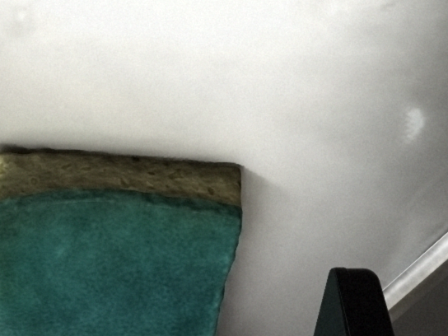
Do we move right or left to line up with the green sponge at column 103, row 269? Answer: right
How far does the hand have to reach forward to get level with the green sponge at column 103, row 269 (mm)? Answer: ~71 millimetres
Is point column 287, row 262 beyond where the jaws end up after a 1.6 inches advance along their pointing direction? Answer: yep
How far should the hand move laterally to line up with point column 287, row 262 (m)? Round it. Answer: right by 0.07 metres
